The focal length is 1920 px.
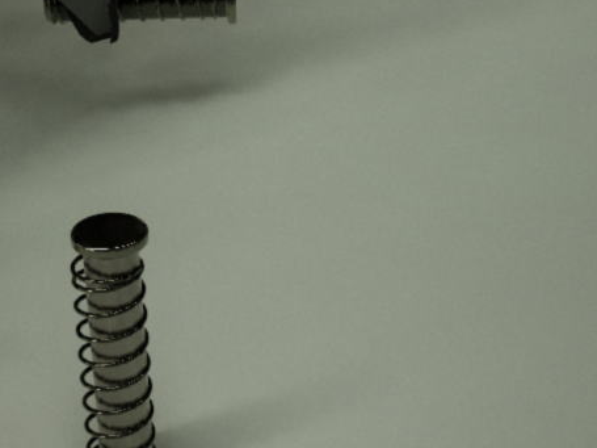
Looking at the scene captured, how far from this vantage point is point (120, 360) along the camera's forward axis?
408 millimetres

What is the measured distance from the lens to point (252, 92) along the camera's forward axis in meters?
0.598

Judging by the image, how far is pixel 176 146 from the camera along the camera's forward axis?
1.859 ft

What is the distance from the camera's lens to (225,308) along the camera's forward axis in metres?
0.486

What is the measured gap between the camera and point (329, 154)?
560 millimetres

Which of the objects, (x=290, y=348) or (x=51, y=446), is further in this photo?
(x=290, y=348)

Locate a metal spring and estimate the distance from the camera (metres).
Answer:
(141, 269), 0.402 metres

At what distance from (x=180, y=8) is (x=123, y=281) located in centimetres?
19.6

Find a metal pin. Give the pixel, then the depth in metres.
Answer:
(225, 8), 0.582 metres

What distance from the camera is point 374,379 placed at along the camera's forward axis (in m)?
0.457

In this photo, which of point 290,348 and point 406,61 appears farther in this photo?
point 406,61

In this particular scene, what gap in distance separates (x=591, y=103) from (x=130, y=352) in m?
0.226

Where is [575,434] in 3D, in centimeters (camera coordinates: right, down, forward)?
(6.2, 4.7, 43.6)

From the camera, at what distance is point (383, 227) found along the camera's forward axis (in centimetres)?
52.1

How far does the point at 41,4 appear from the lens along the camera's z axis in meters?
0.665

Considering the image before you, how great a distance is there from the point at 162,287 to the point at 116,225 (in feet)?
0.313

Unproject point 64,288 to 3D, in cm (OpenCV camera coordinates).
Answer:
(-6.0, 1.7, 49.6)

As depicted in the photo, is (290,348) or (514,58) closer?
(290,348)

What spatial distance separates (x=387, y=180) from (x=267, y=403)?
0.115 m
